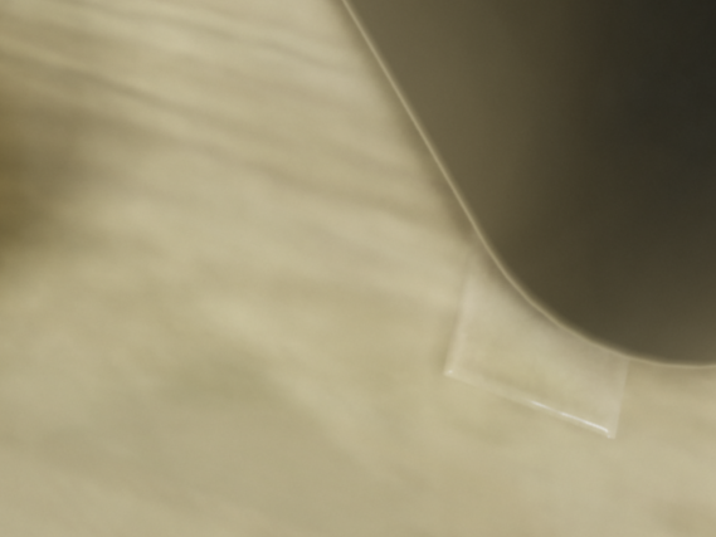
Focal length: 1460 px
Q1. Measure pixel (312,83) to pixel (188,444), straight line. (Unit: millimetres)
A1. 64 mm

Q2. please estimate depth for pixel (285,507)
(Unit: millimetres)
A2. 214 mm

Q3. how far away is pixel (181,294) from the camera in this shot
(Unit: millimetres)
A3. 225 mm

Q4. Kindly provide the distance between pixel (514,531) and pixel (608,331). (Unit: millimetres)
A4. 34 mm

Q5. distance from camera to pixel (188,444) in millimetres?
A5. 216 mm

